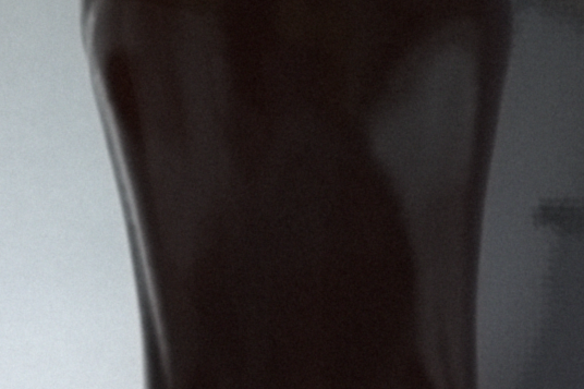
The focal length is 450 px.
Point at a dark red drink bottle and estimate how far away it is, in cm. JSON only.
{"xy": [309, 209], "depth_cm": 4.8}
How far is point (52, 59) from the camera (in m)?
1.548
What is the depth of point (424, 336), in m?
0.054
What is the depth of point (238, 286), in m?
0.050
